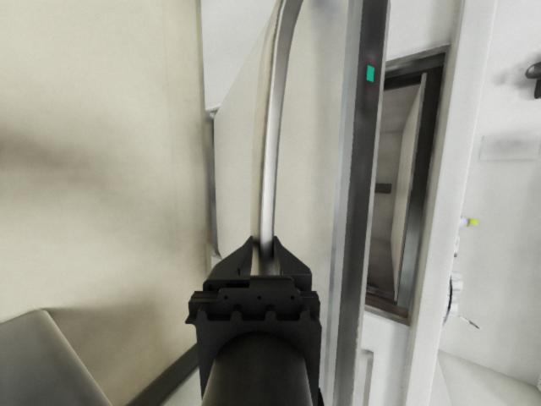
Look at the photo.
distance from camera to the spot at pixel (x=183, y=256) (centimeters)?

It's 81.0cm away.

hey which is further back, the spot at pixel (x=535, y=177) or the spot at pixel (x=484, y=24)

The spot at pixel (x=535, y=177) is more distant.

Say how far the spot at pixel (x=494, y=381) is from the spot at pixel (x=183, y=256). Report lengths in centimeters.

Roughly 144.3cm.

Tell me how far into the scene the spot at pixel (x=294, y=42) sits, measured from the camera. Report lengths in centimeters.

22.0cm, roughly.

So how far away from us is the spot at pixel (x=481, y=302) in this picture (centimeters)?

About 81.6cm from the camera.

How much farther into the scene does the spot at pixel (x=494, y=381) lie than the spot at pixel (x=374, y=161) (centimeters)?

Depth difference is 56.1cm.

